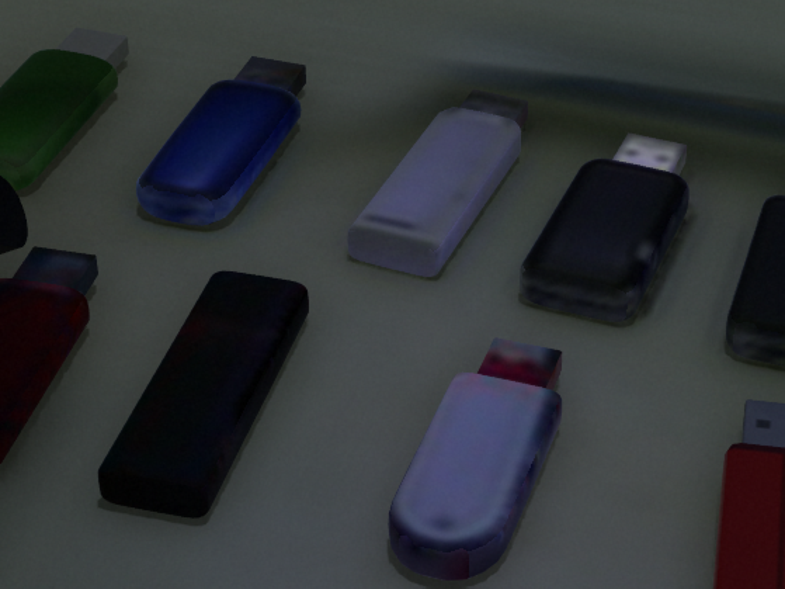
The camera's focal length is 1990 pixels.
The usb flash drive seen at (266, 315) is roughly 19 mm across.
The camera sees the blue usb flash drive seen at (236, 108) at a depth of 391 mm.
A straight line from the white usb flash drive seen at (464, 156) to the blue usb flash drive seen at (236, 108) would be 47 mm long.
